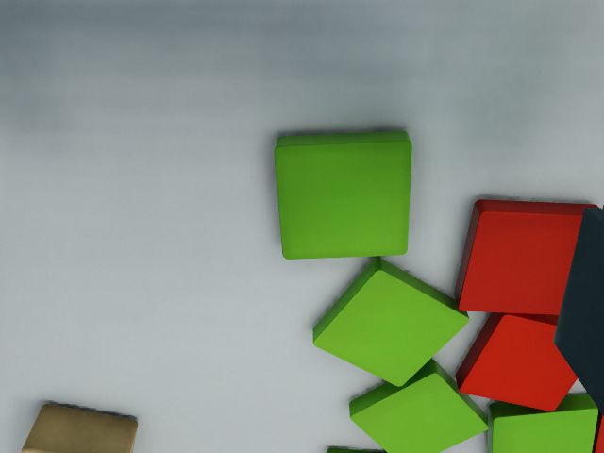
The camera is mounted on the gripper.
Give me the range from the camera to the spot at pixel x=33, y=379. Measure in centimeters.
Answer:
15.3 cm.
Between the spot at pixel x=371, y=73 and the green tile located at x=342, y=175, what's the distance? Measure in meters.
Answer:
0.019 m.
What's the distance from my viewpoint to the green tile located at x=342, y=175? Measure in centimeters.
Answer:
11.6 cm.
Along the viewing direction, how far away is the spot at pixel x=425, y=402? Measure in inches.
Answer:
5.8 in.
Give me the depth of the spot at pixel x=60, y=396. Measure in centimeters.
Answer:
15.6 cm.
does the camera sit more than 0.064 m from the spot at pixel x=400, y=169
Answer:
Yes.
